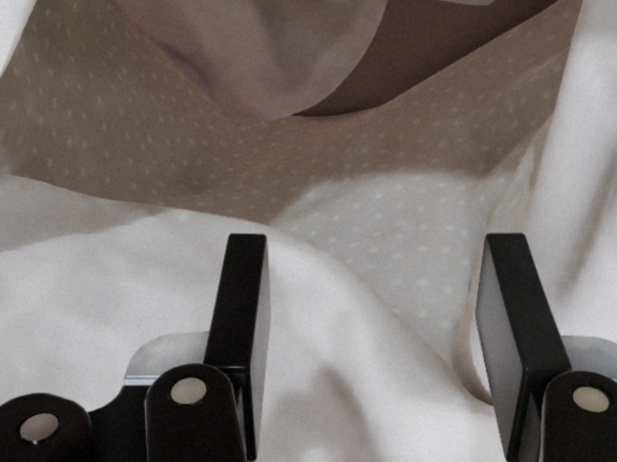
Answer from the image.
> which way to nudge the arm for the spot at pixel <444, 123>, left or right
right
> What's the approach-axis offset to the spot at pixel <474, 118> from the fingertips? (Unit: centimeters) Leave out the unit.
31.4
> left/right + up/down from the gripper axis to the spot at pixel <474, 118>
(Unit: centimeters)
7.9 to the right / 11.4 down
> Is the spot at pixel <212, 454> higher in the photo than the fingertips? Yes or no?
No.
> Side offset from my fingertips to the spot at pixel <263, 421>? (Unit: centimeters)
3.7 to the left
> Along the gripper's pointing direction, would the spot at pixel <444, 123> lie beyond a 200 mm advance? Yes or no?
Yes.
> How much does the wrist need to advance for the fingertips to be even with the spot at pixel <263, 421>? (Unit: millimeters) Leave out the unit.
92
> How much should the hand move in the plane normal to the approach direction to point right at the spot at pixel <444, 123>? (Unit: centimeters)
6.1 to the right / 12.1 down
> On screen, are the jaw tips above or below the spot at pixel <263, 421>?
Above.
